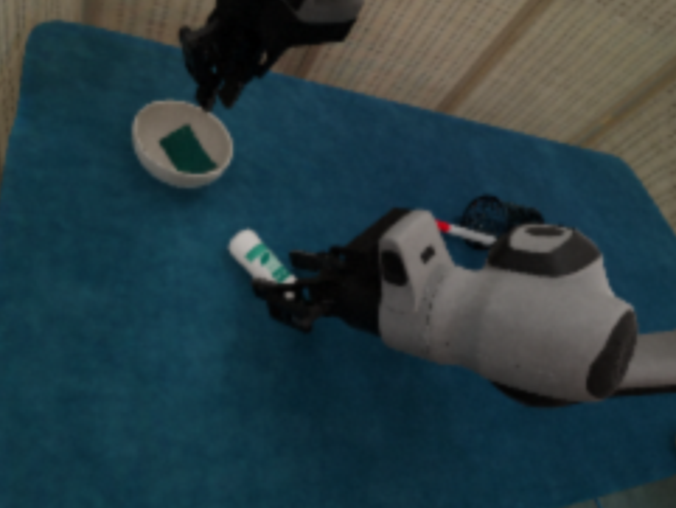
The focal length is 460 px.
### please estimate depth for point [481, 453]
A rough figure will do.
It's 0.59 meters away.

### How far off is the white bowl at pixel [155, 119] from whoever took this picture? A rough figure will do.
Its depth is about 0.56 meters.

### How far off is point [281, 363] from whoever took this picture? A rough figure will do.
Looks like 0.52 meters.

